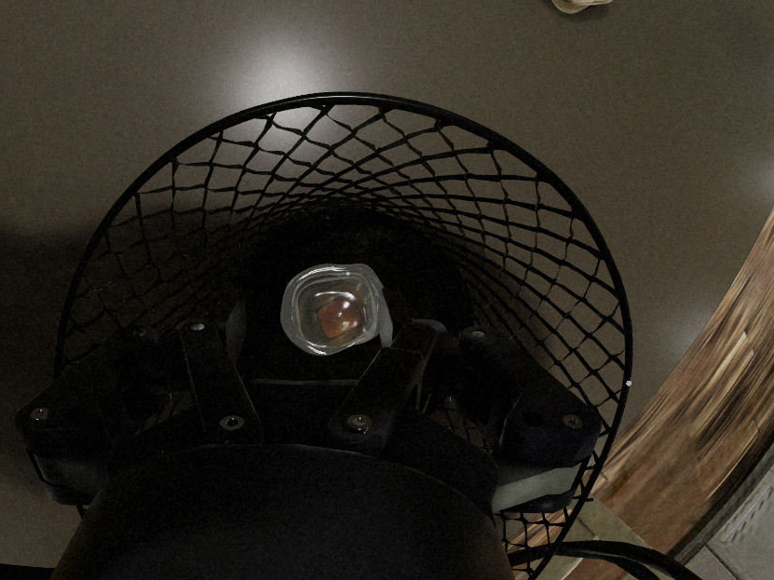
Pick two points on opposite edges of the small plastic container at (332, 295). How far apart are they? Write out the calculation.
True span ≈ 3.9 cm
Opposite edges: (332, 264), (332, 353)
Span in the image = 353 − 264 = 89 px
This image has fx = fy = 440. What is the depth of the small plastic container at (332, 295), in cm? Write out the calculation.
Distance = focal length × true span / span in the image = 440 × 3.9 / 89 = 19.3 cm
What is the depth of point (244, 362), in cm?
21.0
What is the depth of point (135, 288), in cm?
21.2
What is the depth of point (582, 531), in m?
0.32
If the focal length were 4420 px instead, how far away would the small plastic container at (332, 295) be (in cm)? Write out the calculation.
Distance = focal length × true span / span in the image = 4420 × 3.9 / 89 = 193.7 cm
